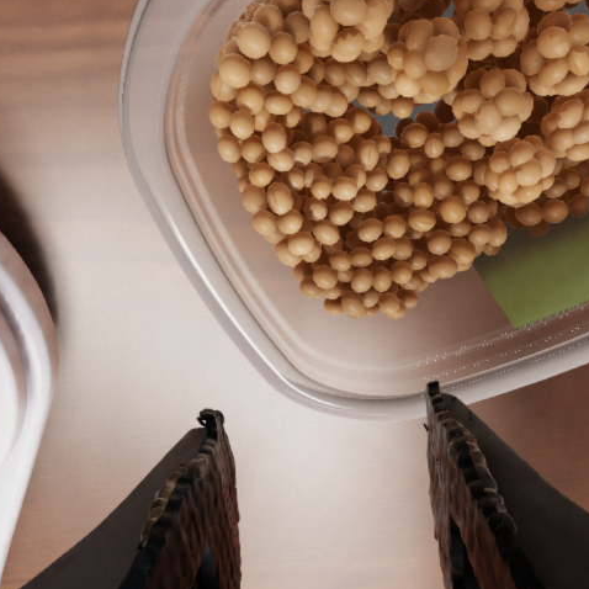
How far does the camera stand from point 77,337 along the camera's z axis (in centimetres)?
21.7

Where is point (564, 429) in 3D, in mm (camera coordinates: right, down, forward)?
(125, 62, 258)

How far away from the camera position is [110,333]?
0.217 meters

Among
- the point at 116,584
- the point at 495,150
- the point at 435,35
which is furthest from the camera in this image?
the point at 495,150

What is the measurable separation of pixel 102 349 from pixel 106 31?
110 millimetres

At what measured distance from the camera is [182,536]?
2.59 inches

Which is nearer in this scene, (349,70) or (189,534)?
(189,534)

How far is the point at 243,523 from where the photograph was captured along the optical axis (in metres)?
0.274

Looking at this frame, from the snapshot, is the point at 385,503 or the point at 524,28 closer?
the point at 524,28

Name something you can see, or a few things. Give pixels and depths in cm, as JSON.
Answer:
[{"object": "beans", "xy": [287, 189], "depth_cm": 14.6}]

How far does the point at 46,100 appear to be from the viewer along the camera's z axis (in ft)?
0.576

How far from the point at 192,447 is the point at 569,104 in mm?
125

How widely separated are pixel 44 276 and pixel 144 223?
0.134 ft

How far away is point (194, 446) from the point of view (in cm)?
8.9

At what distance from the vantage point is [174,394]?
23.3 centimetres

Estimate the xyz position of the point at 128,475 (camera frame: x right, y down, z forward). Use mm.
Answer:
(-73, 80, 253)

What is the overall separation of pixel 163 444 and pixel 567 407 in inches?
7.03

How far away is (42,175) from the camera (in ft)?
0.612
